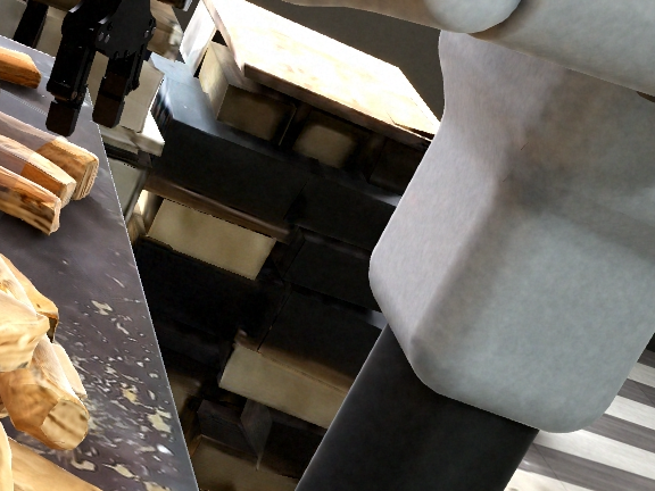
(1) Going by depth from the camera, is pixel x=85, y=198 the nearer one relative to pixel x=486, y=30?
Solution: Nope.
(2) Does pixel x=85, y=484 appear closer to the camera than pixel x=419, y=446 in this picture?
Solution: Yep.
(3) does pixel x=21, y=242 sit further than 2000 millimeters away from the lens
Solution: Nope.
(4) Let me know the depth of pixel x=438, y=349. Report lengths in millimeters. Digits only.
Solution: 1122
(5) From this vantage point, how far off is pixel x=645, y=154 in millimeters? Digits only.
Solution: 1035
